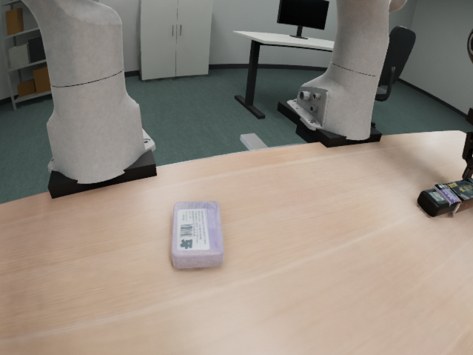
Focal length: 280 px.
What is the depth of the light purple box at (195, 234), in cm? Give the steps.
Physical span ≈ 5.6 cm
Edge pixels: (171, 234), (222, 234)
Span in the image = 222 - 171 = 51 px
Distance = focal length · physical span / span in the image = 280 · 5.6 / 51 = 30.7 cm
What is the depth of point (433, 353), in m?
0.224
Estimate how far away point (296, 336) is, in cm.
23.9
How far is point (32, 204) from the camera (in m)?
0.322
